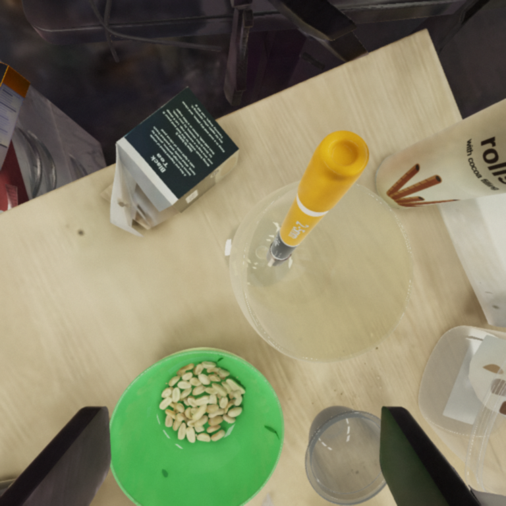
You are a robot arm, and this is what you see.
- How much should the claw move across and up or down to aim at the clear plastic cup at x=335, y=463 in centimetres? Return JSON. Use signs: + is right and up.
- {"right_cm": 9.8, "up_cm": -20.5}
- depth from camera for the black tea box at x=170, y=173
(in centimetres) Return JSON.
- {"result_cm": 25.0}
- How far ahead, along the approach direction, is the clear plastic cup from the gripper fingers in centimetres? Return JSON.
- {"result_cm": 20.9}
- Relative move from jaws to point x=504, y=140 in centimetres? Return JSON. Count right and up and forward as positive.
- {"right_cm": 16.7, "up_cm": 12.0, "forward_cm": 9.6}
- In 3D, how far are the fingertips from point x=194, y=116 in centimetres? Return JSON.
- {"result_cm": 23.3}
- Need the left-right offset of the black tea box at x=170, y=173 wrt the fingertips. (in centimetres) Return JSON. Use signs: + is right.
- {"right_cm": -6.8}
